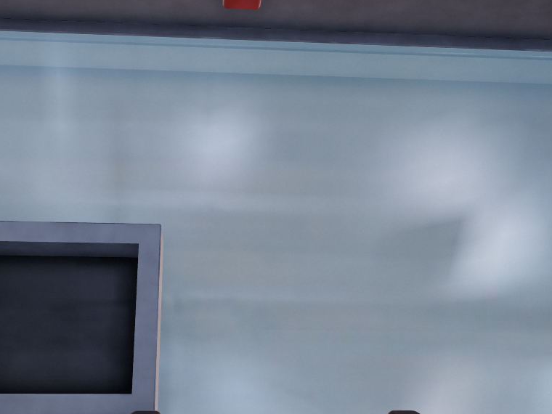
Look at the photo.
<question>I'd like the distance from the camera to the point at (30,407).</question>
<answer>14.4 centimetres</answer>
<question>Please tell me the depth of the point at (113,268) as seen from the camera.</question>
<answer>16.8 centimetres</answer>
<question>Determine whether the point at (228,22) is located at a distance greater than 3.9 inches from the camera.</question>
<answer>yes</answer>
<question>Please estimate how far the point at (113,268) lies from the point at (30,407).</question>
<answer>3.9 centimetres</answer>
